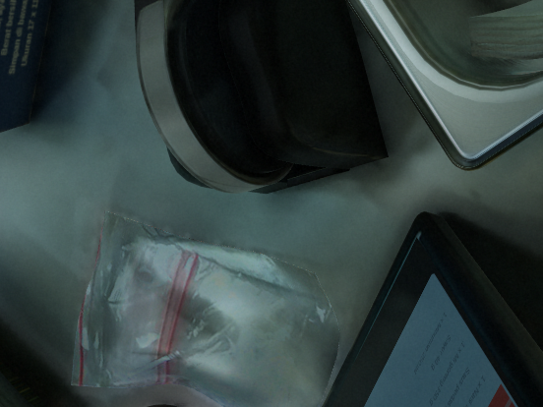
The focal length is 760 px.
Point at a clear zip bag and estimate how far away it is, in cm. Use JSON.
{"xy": [242, 320], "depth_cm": 35.0}
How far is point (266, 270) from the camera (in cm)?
35.3
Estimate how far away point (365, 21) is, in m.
0.231
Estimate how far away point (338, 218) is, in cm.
33.8
